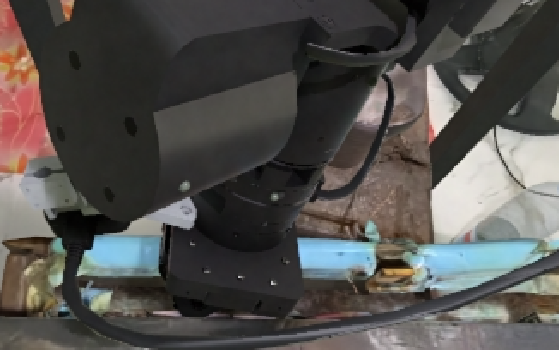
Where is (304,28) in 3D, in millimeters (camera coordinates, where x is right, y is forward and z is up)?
(6, 147, 39)

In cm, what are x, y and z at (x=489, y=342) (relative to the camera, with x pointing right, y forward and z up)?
(11.8, 29.1, -9.8)

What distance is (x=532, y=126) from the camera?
4.151 feet

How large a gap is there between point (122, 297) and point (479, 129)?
2.163ft

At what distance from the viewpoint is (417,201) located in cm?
39.7

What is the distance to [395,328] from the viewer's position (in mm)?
285

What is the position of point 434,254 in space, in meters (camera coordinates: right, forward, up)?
(0.101, 0.343, -0.056)

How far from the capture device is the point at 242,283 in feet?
0.739

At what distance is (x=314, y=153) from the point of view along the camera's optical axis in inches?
8.14

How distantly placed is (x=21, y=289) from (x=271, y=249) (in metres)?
0.164

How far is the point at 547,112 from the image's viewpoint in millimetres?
1282

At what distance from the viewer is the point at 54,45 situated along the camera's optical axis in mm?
140

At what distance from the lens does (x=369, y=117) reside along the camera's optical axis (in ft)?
1.054

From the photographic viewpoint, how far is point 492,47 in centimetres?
132.3
